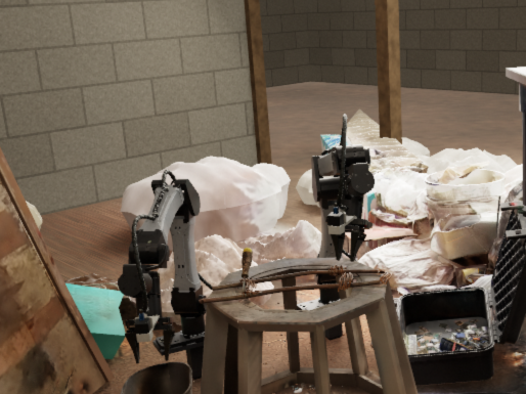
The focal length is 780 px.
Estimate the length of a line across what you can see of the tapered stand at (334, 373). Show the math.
True span ≈ 50.4 cm
Edges: (201, 373), (412, 373)
Apparent span = 412 − 201 = 211 px
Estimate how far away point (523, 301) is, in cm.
189.9
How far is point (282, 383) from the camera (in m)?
2.058
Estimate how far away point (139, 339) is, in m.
1.700
